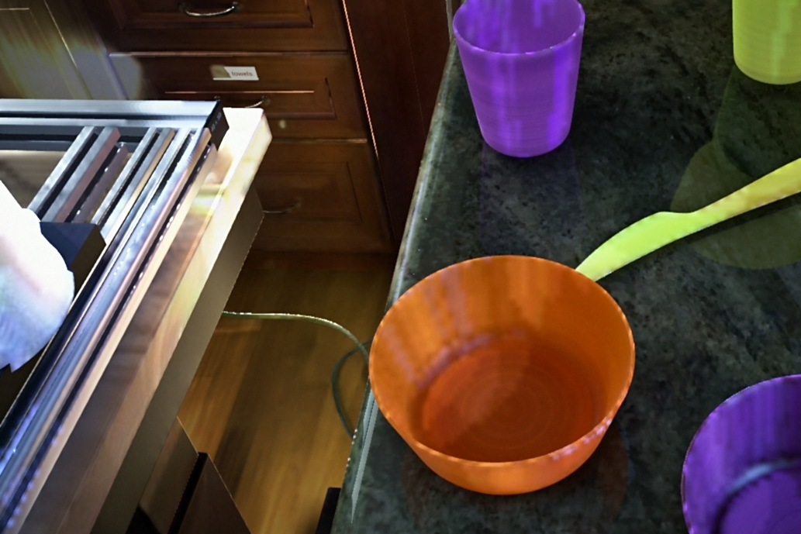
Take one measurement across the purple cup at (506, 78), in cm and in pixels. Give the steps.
Physical span: about 6.6 cm
Opposite edges: (466, 78), (577, 78)
Apparent span = 577 - 466 = 111 px
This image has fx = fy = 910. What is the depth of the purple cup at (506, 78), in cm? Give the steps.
Distance from the camera = focal length * physical span / apparent span = 910 * 6.6 / 111 = 54.1 cm
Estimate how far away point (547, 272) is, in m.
0.444
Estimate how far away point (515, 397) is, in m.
0.444
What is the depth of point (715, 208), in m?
0.518
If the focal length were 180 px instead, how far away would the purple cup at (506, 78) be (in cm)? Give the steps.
Distance from the camera = focal length * physical span / apparent span = 180 * 6.6 / 111 = 10.7 cm
